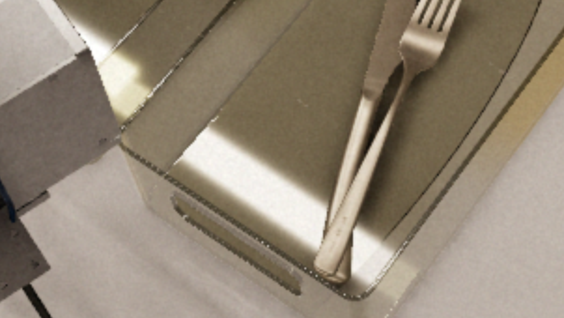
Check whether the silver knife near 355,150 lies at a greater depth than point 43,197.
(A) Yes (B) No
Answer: A
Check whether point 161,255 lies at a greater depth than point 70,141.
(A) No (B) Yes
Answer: B
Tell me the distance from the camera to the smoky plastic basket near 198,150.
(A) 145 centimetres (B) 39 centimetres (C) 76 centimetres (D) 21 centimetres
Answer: C
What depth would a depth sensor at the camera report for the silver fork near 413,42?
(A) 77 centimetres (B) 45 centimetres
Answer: A
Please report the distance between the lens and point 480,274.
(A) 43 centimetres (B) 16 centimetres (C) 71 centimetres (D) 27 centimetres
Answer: C
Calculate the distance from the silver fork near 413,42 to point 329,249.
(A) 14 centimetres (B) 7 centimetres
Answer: A
